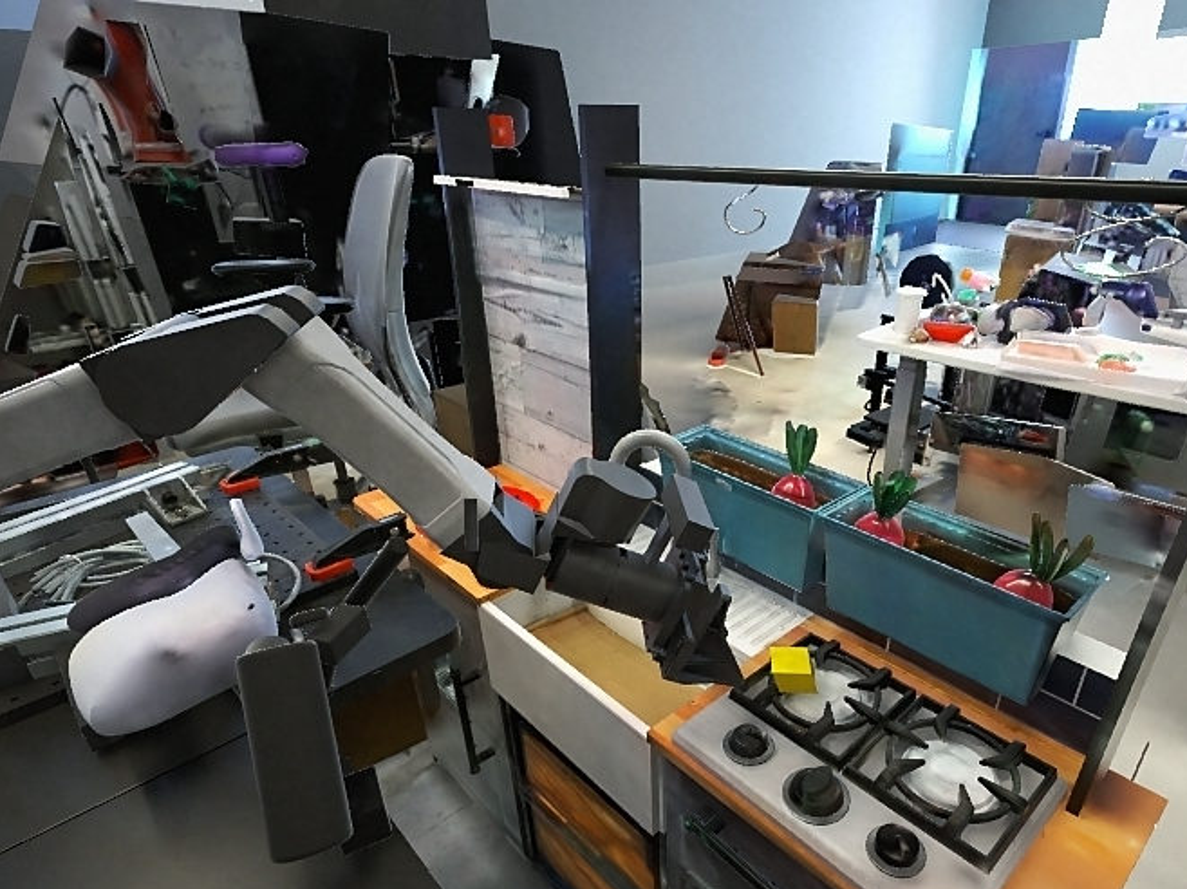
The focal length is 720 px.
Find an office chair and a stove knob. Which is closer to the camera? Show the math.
Office chair: at (365, 244), depth: about 192.9 cm
Stove knob: at (806, 788), depth: about 62.3 cm
Comparison: 62.3 < 192.9
Closer: stove knob
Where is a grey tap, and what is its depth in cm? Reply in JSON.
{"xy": [680, 461], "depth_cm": 86.1}
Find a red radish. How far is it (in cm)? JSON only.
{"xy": [895, 492], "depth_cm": 73.7}
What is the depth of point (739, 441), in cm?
95.8
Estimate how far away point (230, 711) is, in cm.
56.7
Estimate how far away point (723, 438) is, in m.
0.98
